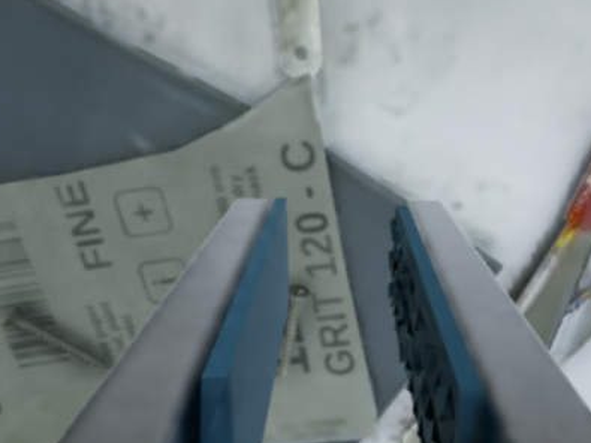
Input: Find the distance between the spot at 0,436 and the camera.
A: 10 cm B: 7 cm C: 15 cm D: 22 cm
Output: D
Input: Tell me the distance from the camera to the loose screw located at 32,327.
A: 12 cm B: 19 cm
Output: B
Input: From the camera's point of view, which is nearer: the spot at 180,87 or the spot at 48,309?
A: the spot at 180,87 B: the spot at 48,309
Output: A
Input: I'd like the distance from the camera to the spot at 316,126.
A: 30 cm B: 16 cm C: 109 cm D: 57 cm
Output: B
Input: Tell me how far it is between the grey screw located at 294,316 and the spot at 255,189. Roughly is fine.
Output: 4 cm.
